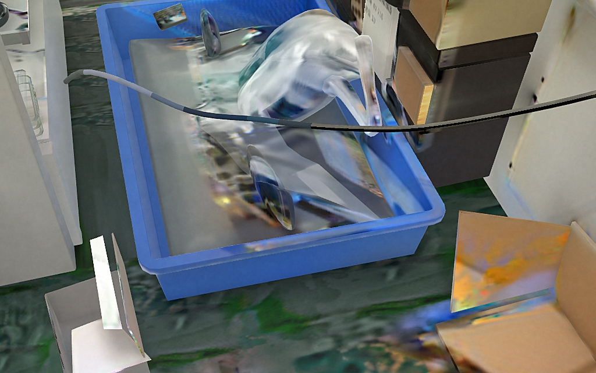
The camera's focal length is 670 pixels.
Is the crumpled clear plastic bag at (295, 70) more than 0.4 meters from where the picture was taken? yep
Find which of the point at (182, 93) and the small white box at (106, 347) lies farther from the camera. Answer in a sentence. I think the point at (182, 93).
Please report the distance between the lens and the point at (153, 57). I need it in m. No need to be exact. Answer in a sentence. The depth is 0.84 meters.
Where along the depth axis is the point at (398, 220), counting from the camera? I need it in m. No need to be exact. Tell me briefly. 0.63 meters from the camera.
How far from the camera would you say the point at (459, 322) is? I need it in m. No need to be exact. Answer in a sentence. The camera is 0.64 meters from the point at (459, 322).
How much further from the camera does the point at (391, 185) appear to be than the point at (535, 342)? I need it in m. No need to be exact. Answer in a sentence. The point at (391, 185) sits 0.10 meters further back.
What's the distance to the point at (25, 23) from the camera position? I need it in m. No need to be exact. Tell me briefly. 0.68 meters.
